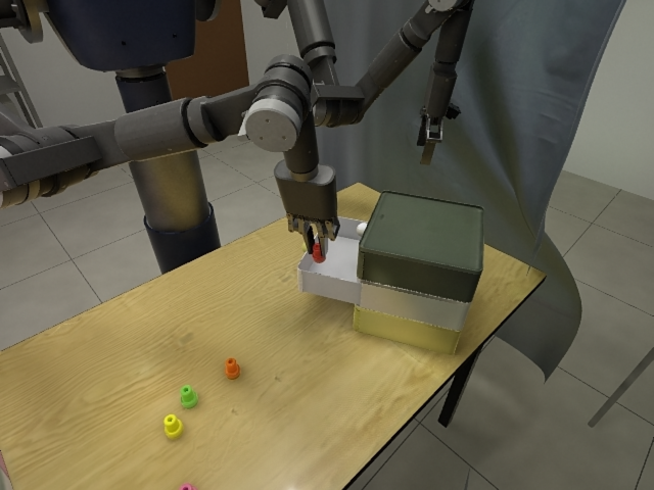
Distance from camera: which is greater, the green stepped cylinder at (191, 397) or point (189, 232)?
point (189, 232)
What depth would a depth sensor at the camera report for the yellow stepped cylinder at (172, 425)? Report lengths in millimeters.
592 millimeters
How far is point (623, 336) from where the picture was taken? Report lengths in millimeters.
1707 millimeters
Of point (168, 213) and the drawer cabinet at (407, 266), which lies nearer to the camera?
the drawer cabinet at (407, 266)
